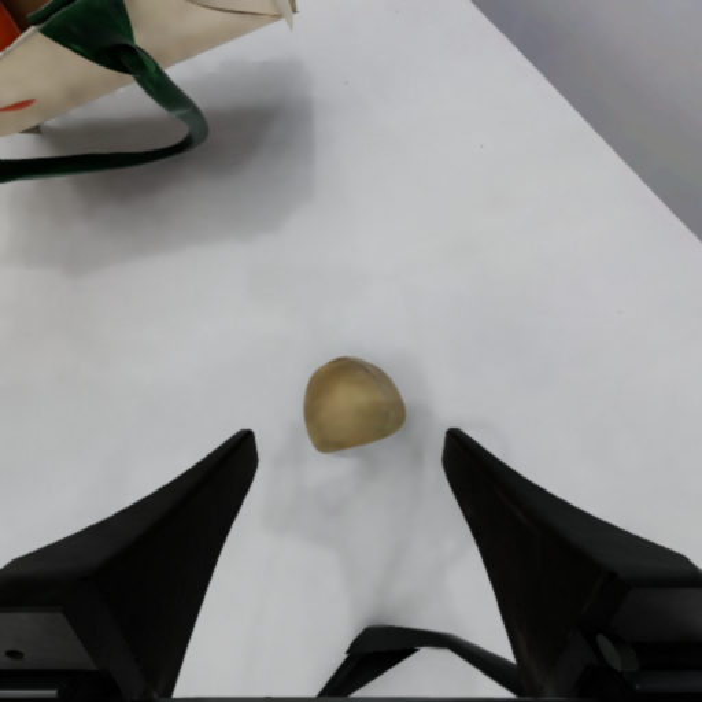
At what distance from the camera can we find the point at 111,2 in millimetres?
86

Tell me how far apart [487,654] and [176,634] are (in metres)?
0.107

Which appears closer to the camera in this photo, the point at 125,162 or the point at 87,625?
the point at 87,625

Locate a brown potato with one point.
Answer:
(340,403)

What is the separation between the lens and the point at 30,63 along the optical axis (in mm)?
107

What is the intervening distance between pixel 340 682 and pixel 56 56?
352 millimetres

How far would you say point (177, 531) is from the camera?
64 millimetres

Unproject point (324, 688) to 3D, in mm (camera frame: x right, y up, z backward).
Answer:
(-15, -190, -132)

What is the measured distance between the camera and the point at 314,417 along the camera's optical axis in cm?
12.4

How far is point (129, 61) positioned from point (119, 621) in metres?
0.199

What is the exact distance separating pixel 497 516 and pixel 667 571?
0.117 ft

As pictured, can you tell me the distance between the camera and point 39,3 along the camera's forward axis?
15.9 cm

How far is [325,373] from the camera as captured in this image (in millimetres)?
131

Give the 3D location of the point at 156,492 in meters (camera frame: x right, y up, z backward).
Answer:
(-0.058, -0.043, -0.071)

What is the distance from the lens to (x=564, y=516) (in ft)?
0.199

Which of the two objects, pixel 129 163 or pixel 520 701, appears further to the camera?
pixel 129 163

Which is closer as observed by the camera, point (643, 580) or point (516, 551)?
point (643, 580)

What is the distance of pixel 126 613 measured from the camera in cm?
4.9
